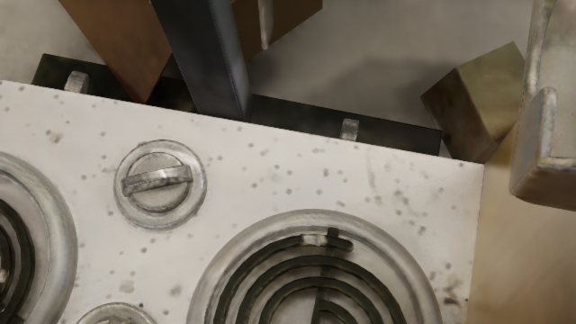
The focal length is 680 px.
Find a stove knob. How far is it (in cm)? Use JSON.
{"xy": [155, 184], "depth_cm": 37.3}
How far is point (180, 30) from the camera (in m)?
0.690
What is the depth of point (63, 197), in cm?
38.9
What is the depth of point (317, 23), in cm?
104.2
